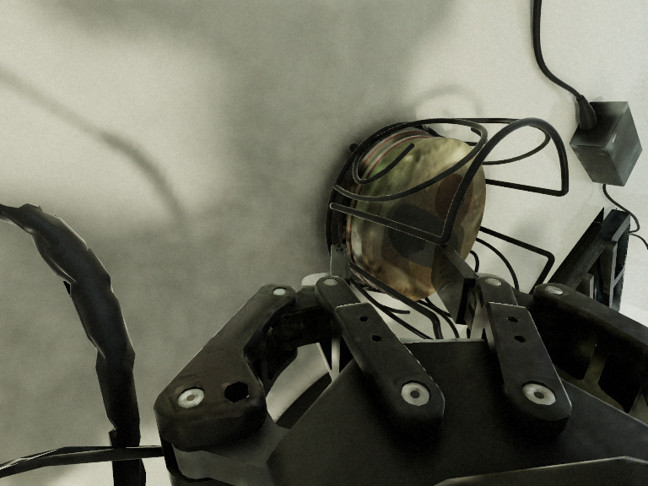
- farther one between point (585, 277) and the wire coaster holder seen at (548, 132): Point (585, 277).
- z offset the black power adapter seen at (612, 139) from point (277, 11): 177 mm.
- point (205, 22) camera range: 135 mm.
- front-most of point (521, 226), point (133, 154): Point (133, 154).
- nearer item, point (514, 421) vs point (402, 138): Point (514, 421).
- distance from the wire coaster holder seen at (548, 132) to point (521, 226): 220 mm.
